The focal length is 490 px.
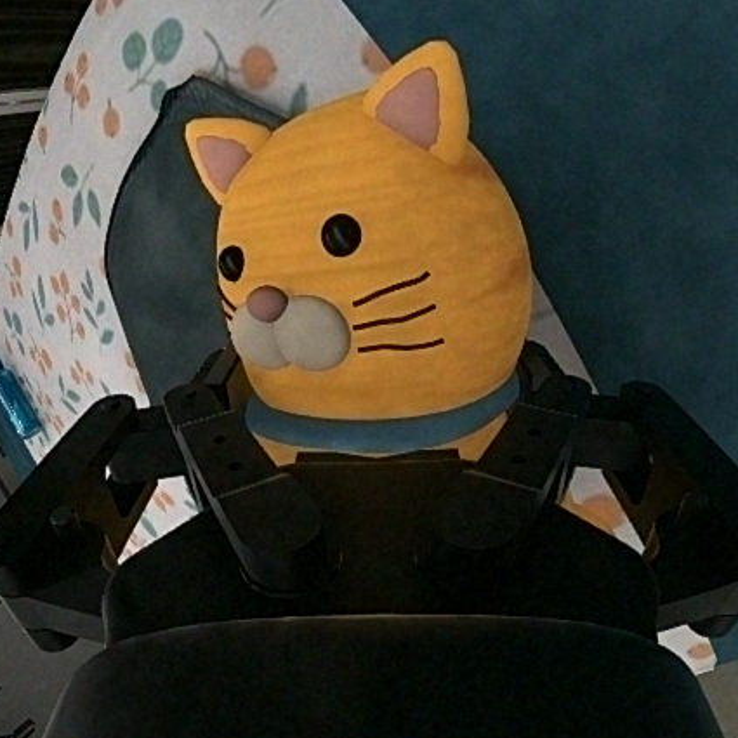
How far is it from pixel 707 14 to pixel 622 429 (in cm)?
17.3

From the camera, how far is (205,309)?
29.4cm

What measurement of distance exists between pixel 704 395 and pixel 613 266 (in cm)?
7.8

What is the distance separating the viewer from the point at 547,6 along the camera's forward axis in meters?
0.153

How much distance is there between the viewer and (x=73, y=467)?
8.3 centimetres

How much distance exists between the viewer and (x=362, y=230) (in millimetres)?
96

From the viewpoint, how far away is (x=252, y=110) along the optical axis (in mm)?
223

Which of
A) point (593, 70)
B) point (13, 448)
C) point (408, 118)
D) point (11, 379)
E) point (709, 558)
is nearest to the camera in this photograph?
point (709, 558)

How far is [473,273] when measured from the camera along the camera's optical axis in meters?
0.101

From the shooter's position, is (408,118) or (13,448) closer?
(408,118)

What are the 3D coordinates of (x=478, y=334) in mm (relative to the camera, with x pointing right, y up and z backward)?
(24, 7, -104)

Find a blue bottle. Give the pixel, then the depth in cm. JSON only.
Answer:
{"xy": [9, 395], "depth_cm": 58.0}

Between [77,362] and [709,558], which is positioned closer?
[709,558]

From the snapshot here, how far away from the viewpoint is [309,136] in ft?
0.353

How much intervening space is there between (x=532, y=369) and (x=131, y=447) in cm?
10.0

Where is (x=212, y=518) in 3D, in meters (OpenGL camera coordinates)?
(-0.025, -0.025, -0.075)

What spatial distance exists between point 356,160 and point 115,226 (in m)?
0.289

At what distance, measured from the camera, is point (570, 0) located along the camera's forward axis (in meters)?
0.148
